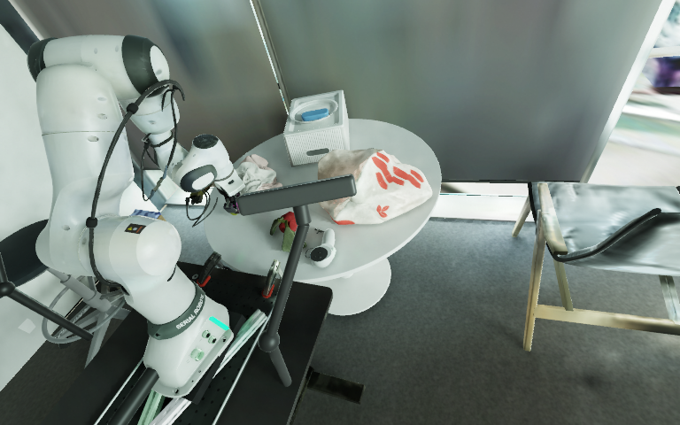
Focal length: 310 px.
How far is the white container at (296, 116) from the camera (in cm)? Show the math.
Real size ≈ 22.5 cm
Edges: (291, 118), (337, 103)
Size in the image = √((337 − 291)² + (118 − 103)²) = 48 px
Distance = focal length × real size ÷ size in the image = 310 × 22.5 ÷ 48 = 145.3 cm
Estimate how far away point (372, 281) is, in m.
1.76
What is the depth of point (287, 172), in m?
1.41
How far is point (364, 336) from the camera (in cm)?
156.0
